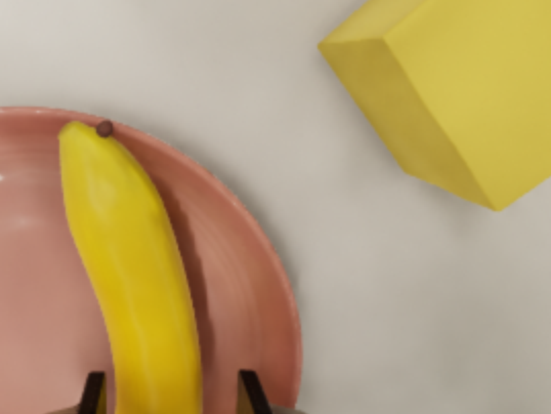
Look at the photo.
How far back is the yellow banana located at (162,406) relative to the yellow cube located at (541,62), as seen by the camera? Answer in cm. Digits only. -> 2.7
camera to the spot at pixel (363,341) distance pls
Answer in cm. Digits only. -> 24.2
From where the camera sits, does the spot at pixel (171,189) lie nearer than the spot at pixel (474,160)? -> nope
How far away does the spot at pixel (533,236) sit from the point where this was shot? Answer in cm. Digits only. -> 24.5
Less than 54 cm between the lens and the spot at pixel (406,175)? -> yep
How far into the scene is the spot at pixel (316,408), counting from the camera? Answer in cm. Digits only. -> 24.6
